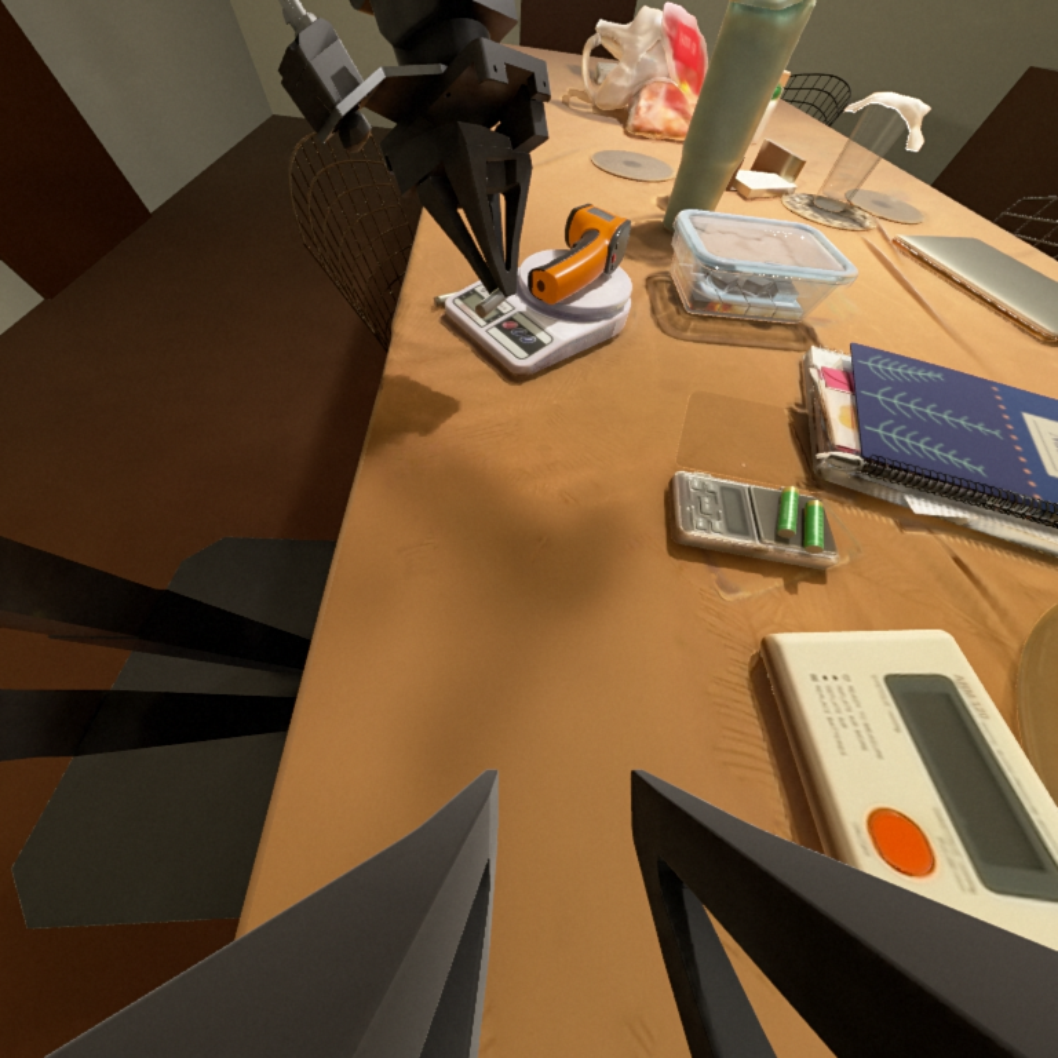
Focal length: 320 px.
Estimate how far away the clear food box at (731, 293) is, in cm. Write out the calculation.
Actual size ≈ 17.2 cm
Edges: (673, 280), (812, 312)
Apparent size = √((812 - 673)² + (312 - 280)²) = 143 px
Distance = focal length · actual size / apparent size = 320 · 17.2 / 143 = 38.5 cm
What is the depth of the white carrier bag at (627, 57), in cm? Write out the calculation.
Actual size ≈ 20.3 cm
Edges: (581, 63), (665, 53)
Apparent size = √((665 - 581)² + (63 - 53)²) = 85 px
Distance = focal length · actual size / apparent size = 320 · 20.3 / 85 = 76.4 cm
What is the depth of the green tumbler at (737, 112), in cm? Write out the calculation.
Actual size ≈ 8.9 cm
Edges: (698, 95), (760, 123)
Apparent size = √((760 - 698)² + (123 - 95)²) = 68 px
Distance = focal length · actual size / apparent size = 320 · 8.9 / 68 = 41.9 cm
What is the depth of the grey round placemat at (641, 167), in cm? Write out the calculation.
Actual size ≈ 17.7 cm
Edges: (591, 159), (674, 173)
Apparent size = √((674 - 591)² + (173 - 159)²) = 84 px
Distance = focal length · actual size / apparent size = 320 · 17.7 / 84 = 67.4 cm
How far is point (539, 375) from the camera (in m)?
0.328
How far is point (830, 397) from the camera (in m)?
0.302
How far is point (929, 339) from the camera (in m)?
0.435
